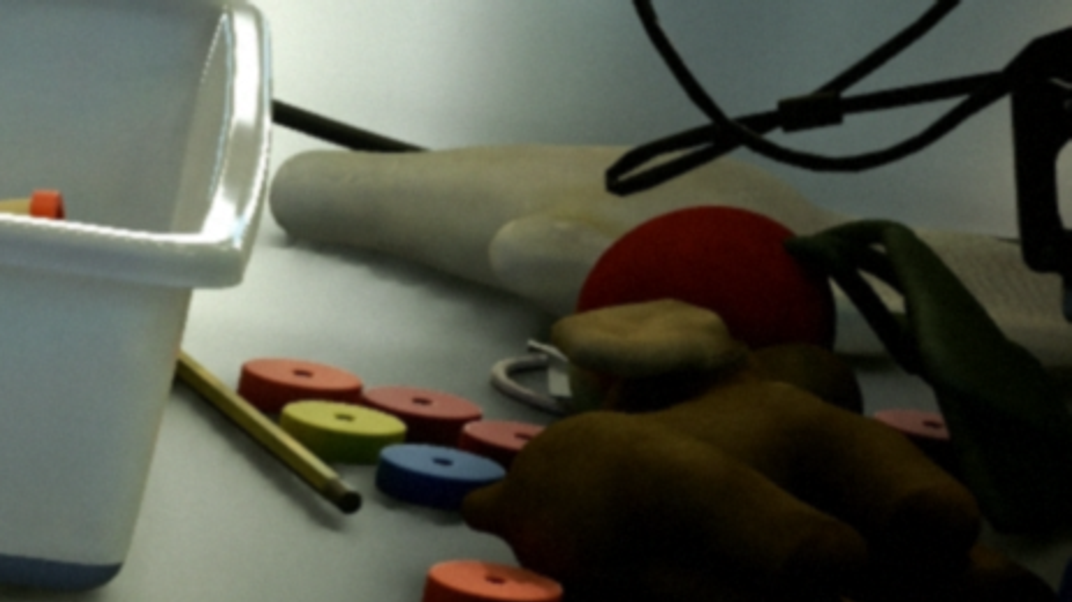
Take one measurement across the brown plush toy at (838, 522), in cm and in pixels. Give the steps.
Real size ≈ 14.1 cm
Opposite edges: (546, 427), (1055, 594)
Size in pixels = √((1055 − 546)² + (594 − 427)²) = 536 px
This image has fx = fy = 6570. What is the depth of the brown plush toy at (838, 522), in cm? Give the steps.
Distance = focal length × real size ÷ size in pixels = 6570 × 14.1 ÷ 536 = 172.8 cm
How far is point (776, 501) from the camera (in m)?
1.70
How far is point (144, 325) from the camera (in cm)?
165.2
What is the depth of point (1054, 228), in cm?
200.5
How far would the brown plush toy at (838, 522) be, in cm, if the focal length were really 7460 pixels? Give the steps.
Distance = focal length × real size ÷ size in pixels = 7460 × 14.1 ÷ 536 = 196.2 cm
